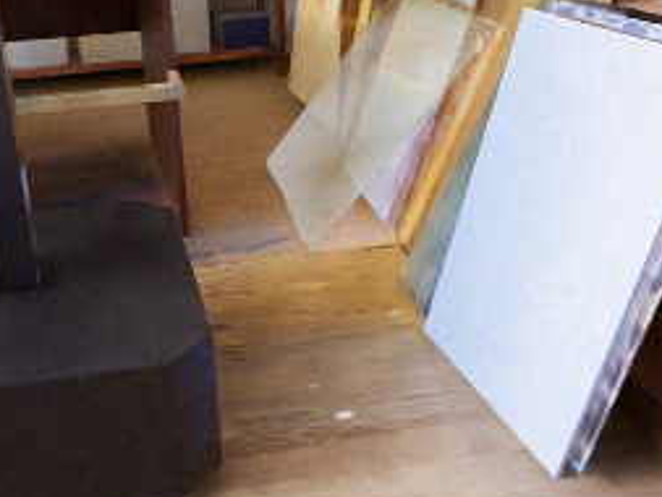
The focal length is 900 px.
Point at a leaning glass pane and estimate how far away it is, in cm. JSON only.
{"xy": [362, 124], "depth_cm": 210.7}
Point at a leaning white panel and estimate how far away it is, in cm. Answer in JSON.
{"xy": [511, 278], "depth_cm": 138.0}
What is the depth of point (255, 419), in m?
1.400
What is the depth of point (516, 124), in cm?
141.5
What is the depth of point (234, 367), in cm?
155.0
